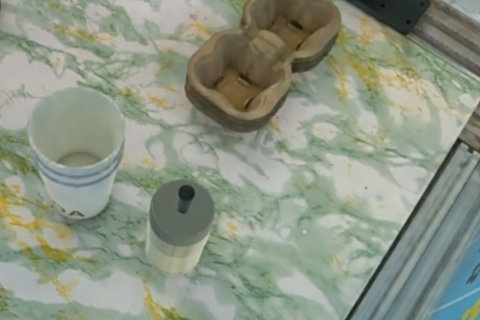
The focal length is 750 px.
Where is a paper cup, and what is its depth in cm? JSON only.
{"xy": [75, 126], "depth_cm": 75.1}
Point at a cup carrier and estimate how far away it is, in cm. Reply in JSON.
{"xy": [312, 14], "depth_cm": 90.6}
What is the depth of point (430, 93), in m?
0.950
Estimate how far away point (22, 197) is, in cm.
80.1
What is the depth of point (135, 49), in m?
0.905
